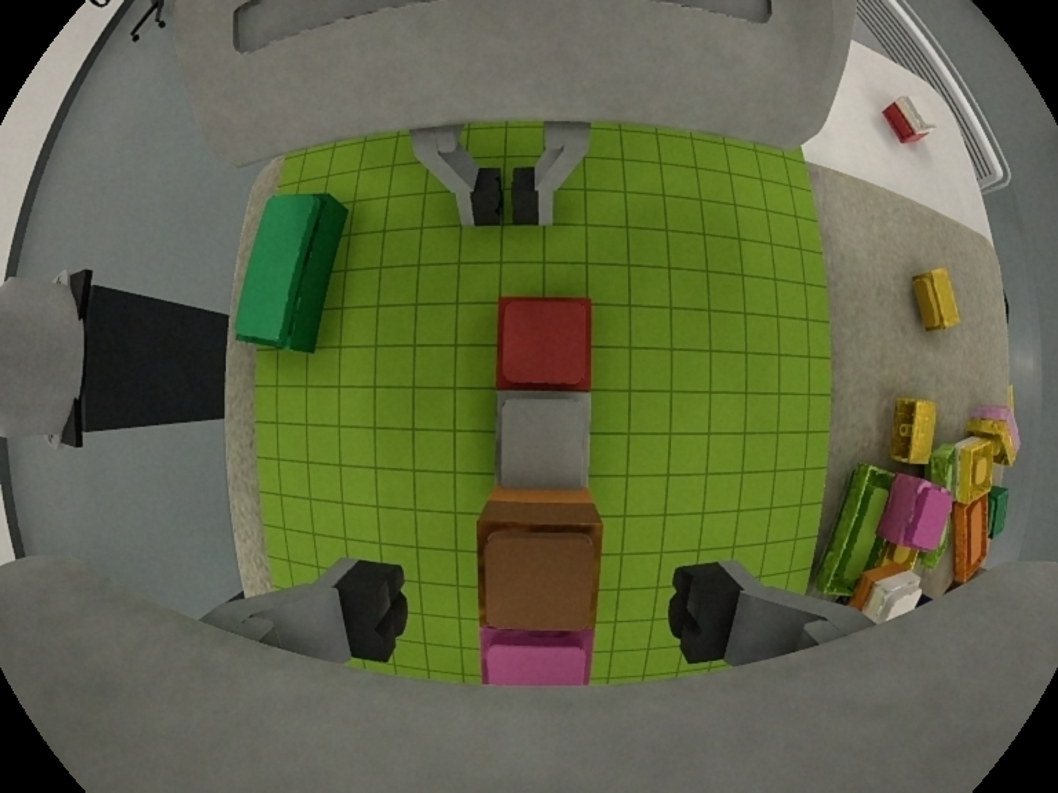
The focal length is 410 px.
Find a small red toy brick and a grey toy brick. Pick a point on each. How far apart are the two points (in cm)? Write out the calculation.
Small red toy brick: at (531, 326), depth ≈ 13.1 cm
Grey toy brick: at (550, 446), depth ≈ 13.1 cm
Difference across the image ≈ 3.9 cm
Depth difference = 13.1 − 13.1 = 0.0 cm
Straight-line distance = √(difference across the image² + depth difference²) = √(3.9² + 0.0²) = 3.9 cm
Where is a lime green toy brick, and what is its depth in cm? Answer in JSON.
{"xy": [854, 521], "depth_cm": 14.7}
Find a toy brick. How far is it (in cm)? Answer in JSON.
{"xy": [987, 415], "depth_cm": 13.5}
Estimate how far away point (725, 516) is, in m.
0.15
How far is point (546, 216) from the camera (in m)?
0.14
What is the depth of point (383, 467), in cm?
15.3
